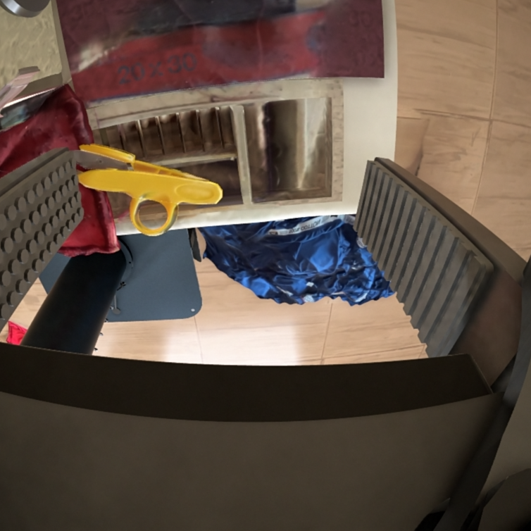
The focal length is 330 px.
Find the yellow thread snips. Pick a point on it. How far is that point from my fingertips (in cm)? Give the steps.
Where the fingertips would meet: at (221, 171), depth ≈ 10.1 cm
Yellow thread snips: at (172, 185), depth ≈ 22.5 cm
Ahead = object depth - fingertip depth = 22.5 - 10.1 = 12.4 cm
Right of the fingertips ≈ -3.4 cm
Down from the fingertips ≈ -2.4 cm
Distance = √(ahead² + right² + down²) = √(12.4² + (-3.4)² + (-2.4)²) = 13.1 cm
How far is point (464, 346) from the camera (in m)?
0.046
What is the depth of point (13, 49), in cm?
12.4
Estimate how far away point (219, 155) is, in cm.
21.9
